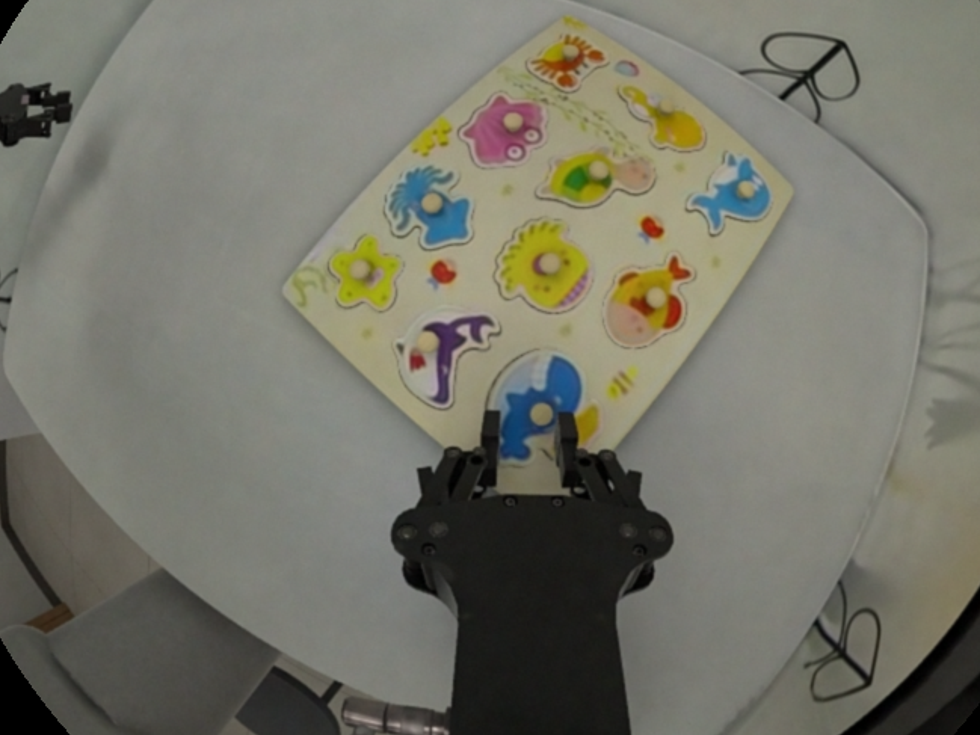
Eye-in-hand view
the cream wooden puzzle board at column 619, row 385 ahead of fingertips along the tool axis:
5.6 cm
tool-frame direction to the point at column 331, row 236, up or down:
up
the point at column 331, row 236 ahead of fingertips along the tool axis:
10.0 cm
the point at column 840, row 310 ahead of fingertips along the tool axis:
9.2 cm
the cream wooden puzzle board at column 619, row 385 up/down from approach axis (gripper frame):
down 1.5 cm
